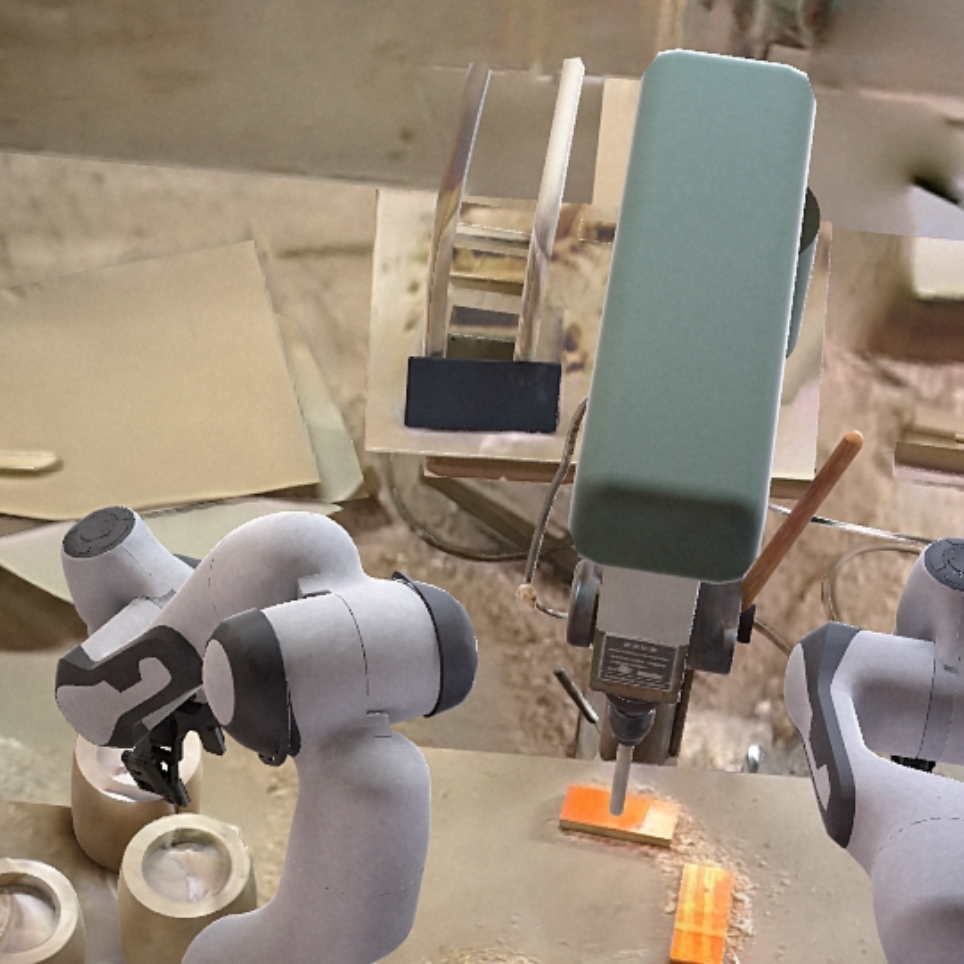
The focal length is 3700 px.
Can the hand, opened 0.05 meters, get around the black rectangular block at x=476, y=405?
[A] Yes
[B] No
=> [B]
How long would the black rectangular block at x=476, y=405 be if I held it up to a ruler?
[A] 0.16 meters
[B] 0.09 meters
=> [A]
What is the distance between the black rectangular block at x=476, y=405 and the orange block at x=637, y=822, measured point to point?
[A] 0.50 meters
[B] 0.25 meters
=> [A]
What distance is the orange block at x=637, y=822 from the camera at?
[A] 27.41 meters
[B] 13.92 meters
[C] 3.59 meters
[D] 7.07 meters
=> [C]
